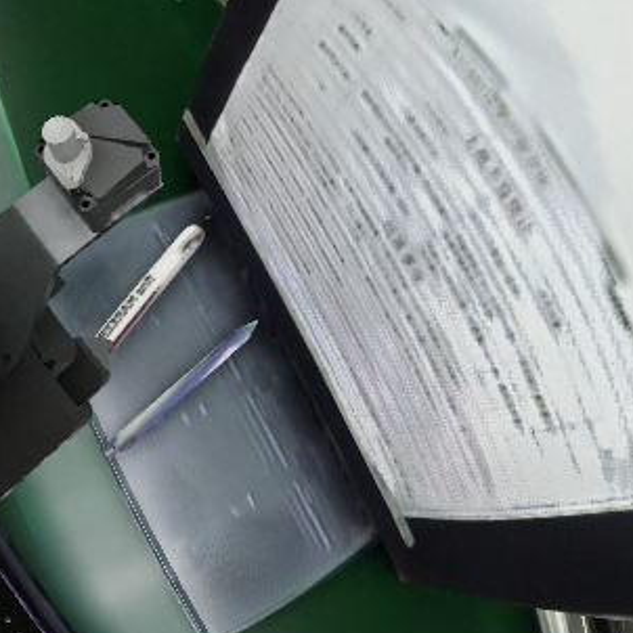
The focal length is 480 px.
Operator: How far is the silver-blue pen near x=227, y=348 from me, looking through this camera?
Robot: roughly 33.4 centimetres
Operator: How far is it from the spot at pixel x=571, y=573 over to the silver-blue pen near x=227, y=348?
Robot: roughly 26.1 centimetres
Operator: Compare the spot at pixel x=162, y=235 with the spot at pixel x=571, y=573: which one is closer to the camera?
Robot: the spot at pixel x=571, y=573
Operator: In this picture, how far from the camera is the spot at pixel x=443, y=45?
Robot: roughly 16.5 centimetres
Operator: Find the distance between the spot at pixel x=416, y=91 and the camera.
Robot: roughly 18.5 centimetres
